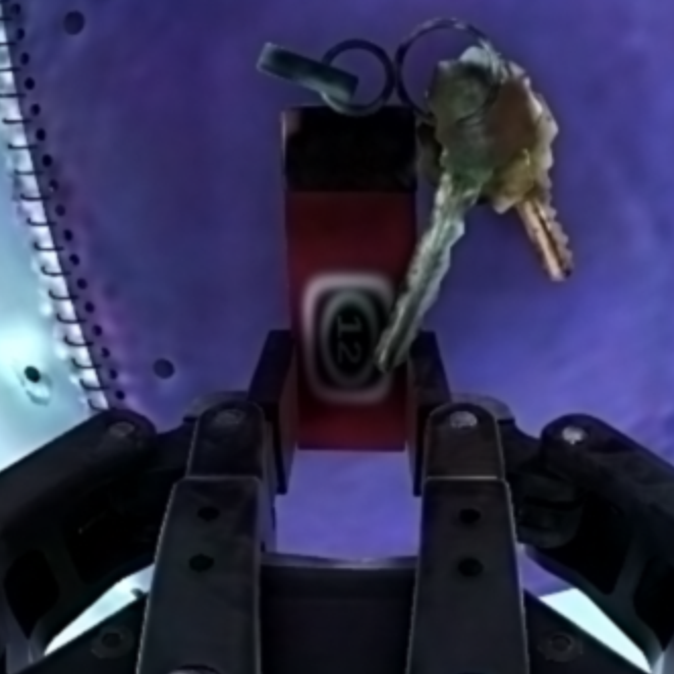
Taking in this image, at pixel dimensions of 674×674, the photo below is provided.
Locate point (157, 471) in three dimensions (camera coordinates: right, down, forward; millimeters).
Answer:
(-30, 23, 96)

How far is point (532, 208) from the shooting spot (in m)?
0.128

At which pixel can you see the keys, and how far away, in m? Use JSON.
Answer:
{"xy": [351, 222], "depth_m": 0.126}

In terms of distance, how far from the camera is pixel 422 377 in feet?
0.392

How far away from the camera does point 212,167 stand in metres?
0.160

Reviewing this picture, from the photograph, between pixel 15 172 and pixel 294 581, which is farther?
pixel 15 172

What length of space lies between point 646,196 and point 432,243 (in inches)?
3.37

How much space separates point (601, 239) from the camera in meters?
0.167

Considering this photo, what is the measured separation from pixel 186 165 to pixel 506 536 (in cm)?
13.2

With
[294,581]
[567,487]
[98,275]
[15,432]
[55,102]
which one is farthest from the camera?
[15,432]

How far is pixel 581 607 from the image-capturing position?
0.243 metres

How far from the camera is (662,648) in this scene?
0.239ft

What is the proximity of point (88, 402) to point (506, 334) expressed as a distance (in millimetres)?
138

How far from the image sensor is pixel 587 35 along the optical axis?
5.61 inches

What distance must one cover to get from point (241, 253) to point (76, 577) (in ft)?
0.344

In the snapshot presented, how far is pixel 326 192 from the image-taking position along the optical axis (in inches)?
4.90

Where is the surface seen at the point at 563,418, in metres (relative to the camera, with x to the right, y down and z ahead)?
(0.039, 0.015, 0.099)

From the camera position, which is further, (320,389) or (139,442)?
(320,389)
